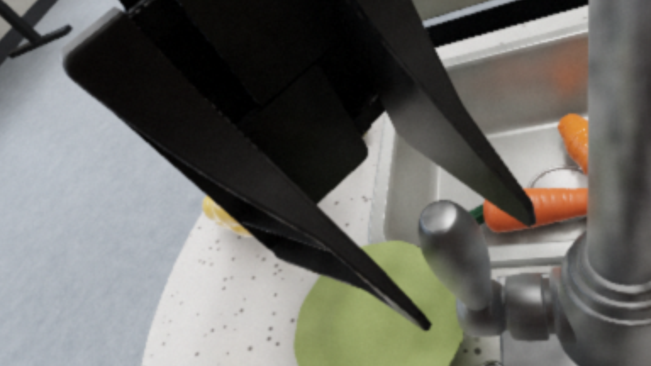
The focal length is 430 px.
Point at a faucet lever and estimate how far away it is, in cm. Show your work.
Position in the image: (465, 261)
Opposite edges: (440, 281), (489, 256)
Apparent size = √((489 - 440)² + (281 - 256)²) = 55 px
True size ≈ 1.8 cm
Depth = focal length · true size / apparent size = 430 · 1.8 / 55 = 14.1 cm
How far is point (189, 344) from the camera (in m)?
0.292
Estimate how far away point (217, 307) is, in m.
0.300
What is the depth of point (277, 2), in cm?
13.8
